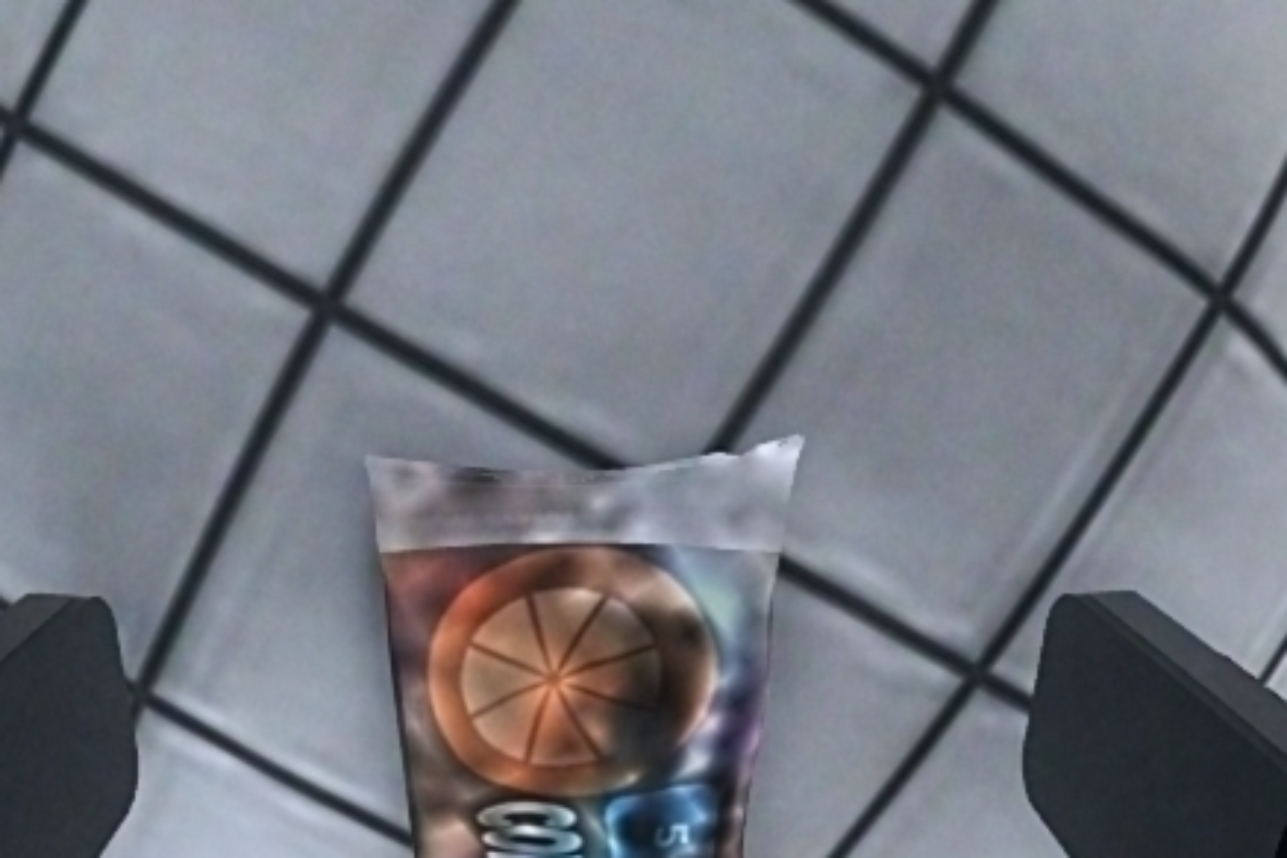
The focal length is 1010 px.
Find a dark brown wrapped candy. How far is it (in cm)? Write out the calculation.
Pixel: (624, 589)
Endpoints: (396, 713), (766, 696)
Span in the image = sqrt((766 - 396)^2 + (713 - 696)^2) = 370 px
Actual span: about 3.6 cm
Distance from the camera = focal length * actual span / span in the image = 1010 * 3.6 / 370 = 9.8 cm
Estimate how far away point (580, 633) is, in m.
0.091
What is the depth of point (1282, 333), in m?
0.089
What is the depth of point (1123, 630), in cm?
7.2
